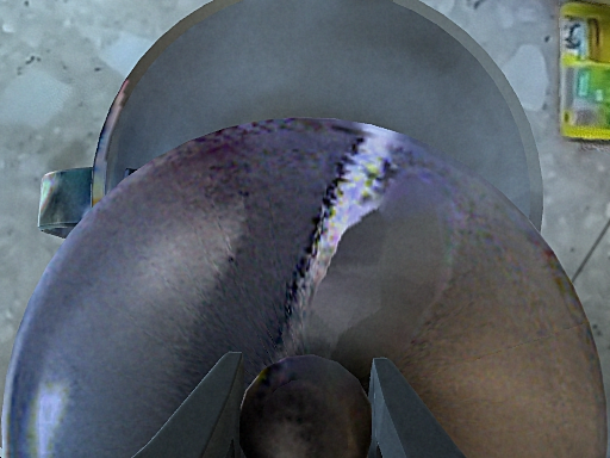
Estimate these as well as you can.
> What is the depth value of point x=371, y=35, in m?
0.190m
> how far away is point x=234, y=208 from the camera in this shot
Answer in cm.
12.2cm
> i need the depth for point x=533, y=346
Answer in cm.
11.9cm
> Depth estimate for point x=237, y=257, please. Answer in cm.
11.9cm
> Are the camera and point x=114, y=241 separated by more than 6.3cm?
yes
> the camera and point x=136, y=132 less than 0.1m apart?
no
